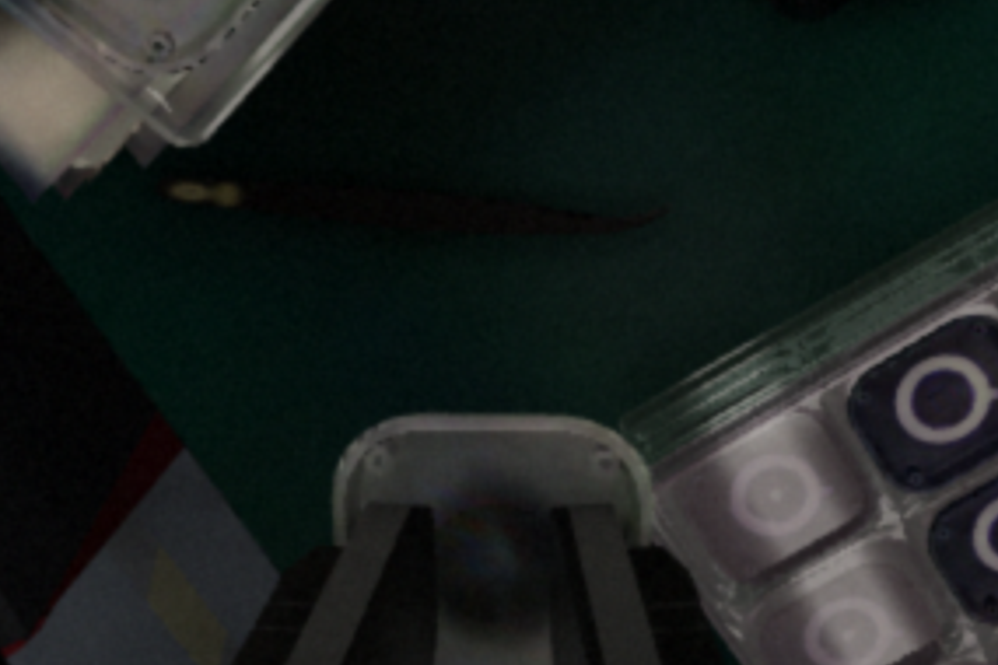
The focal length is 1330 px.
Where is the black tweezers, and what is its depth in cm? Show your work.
Location: (330, 201)
Edges: (158, 194), (650, 223)
Size in pixels = sqrt((650 - 158)^2 + (223 - 194)^2) = 493 px
True size ≈ 12.8 cm
Depth = focal length * true size / size in pixels = 1330 * 12.8 / 493 = 34.5 cm
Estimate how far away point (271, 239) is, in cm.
35.3
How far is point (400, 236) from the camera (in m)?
0.354
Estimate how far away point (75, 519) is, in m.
0.433
